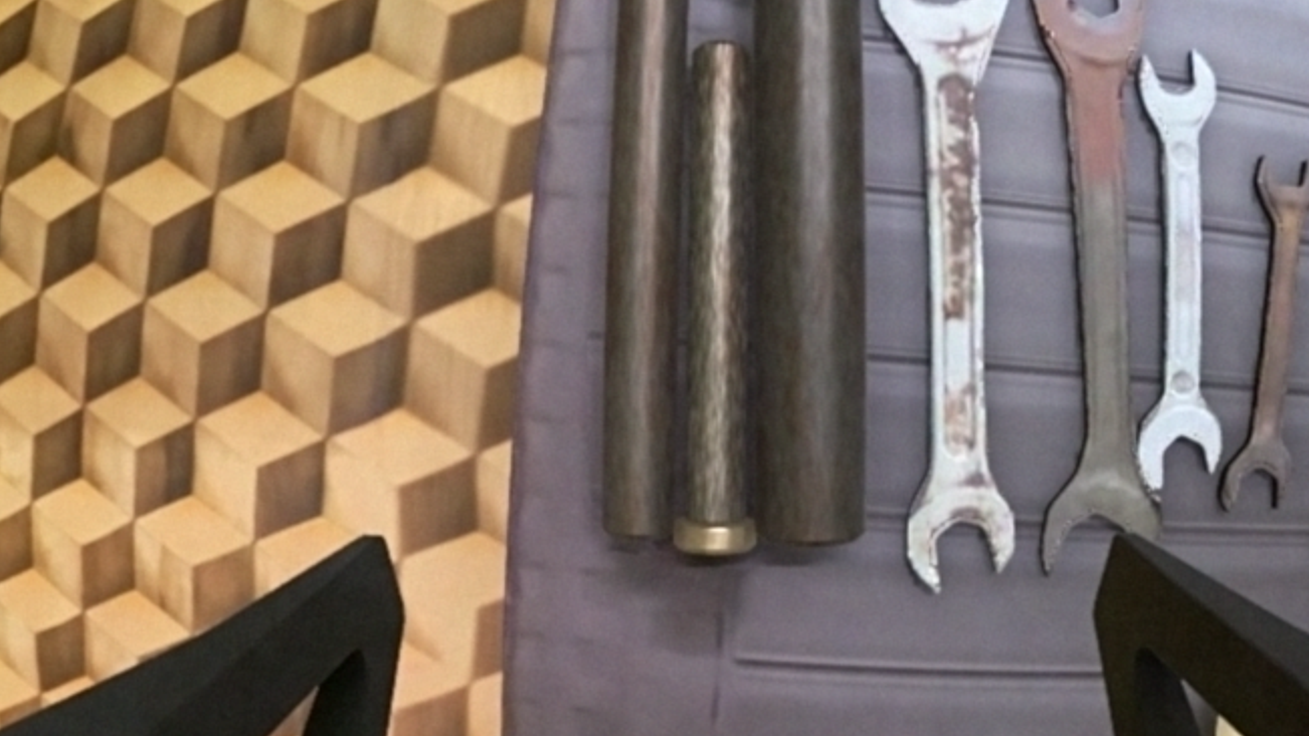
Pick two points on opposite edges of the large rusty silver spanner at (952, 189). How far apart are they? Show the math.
Real size ≈ 15.2 cm
Endpoints: (942, 4), (972, 522)
Apparent size = √((972 − 942)² + (522 − 4)²) = 519 px
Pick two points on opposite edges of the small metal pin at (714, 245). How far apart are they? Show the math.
Real size ≈ 14.0 cm
Endpoints: (714, 40), (714, 555)
Apparent size = 555 − 40 = 515 px
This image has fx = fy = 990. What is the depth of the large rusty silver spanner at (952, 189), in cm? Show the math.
Depth = focal length × real size / apparent size = 990 × 15.2 / 519 = 29.0 cm
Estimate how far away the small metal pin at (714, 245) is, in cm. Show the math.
Depth = focal length × real size / apparent size = 990 × 14.0 / 515 = 26.9 cm
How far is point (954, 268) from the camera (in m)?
0.278
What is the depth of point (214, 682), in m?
0.072
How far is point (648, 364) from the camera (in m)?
0.260
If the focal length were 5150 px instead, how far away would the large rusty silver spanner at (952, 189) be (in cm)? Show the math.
Depth = focal length × real size / apparent size = 5150 × 15.2 / 519 = 150.8 cm
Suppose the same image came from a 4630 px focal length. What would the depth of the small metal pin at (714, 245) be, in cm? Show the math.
Depth = focal length × real size / apparent size = 4630 × 14.0 / 515 = 125.9 cm
